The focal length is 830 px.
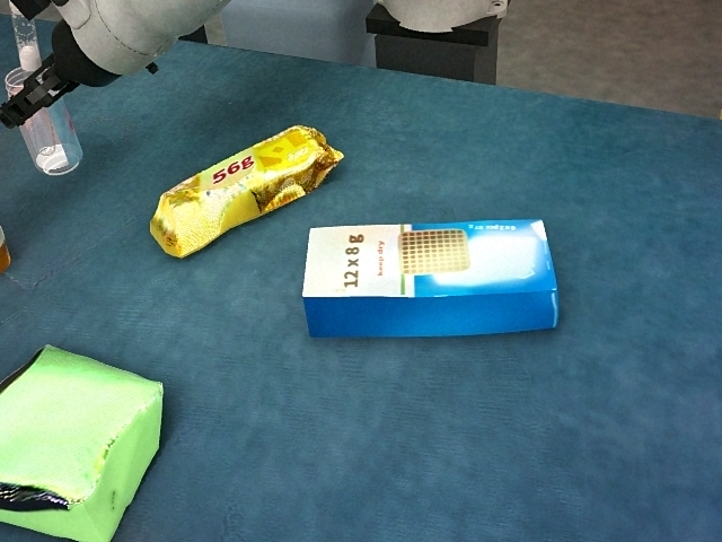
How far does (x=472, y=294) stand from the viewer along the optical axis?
2.293 ft

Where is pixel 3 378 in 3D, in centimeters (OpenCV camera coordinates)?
(-31.5, 9.5, 73.6)

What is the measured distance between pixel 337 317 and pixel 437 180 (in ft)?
0.798

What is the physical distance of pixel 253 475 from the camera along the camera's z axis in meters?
0.646

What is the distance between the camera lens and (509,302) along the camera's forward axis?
70.4 centimetres

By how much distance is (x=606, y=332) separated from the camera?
2.381ft

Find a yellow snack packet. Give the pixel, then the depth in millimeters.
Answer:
[260, 189], 846 millimeters

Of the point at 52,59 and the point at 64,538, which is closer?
the point at 64,538

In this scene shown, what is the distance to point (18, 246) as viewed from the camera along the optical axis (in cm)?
86.5

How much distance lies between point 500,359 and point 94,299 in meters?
0.389

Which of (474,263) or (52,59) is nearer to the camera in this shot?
(474,263)

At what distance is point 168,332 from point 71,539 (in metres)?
0.207

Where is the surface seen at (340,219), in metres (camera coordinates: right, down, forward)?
(-0.022, -0.053, 0.861)

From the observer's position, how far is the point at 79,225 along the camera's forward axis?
34.79 inches

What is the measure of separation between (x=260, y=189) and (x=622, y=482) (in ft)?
1.457

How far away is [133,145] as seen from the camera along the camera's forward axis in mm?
985

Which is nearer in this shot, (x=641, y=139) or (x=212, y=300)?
(x=212, y=300)

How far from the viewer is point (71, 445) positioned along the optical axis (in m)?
0.622
